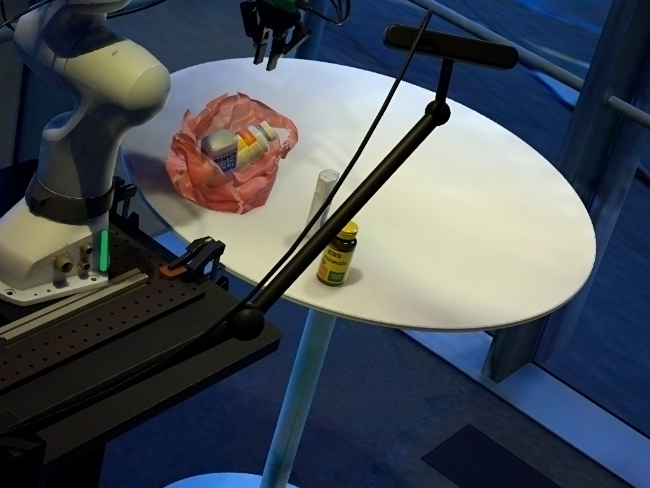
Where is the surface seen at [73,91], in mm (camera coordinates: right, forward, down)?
(-348, 1986, -211)

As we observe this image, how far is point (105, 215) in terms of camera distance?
2.14 metres

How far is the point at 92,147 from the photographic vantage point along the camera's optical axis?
2.03 m

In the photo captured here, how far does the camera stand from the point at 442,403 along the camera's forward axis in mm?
3898

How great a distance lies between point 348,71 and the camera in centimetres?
303.4

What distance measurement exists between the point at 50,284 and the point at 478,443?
1.92m

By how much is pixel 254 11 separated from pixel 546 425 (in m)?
1.85

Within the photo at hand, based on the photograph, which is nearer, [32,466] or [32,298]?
[32,466]

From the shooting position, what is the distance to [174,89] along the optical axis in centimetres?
277.4

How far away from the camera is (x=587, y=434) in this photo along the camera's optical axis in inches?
153.80

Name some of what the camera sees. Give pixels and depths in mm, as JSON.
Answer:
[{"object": "yellow bottle", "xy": [341, 259], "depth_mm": 2313}]

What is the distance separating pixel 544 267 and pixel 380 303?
1.247 ft

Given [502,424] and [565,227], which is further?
[502,424]

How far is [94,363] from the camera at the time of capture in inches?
81.40

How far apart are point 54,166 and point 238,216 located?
1.534 ft

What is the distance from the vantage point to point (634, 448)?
389.8cm

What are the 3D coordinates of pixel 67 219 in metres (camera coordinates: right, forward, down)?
(-0.375, 2.086, -0.036)

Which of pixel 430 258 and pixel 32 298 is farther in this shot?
pixel 430 258
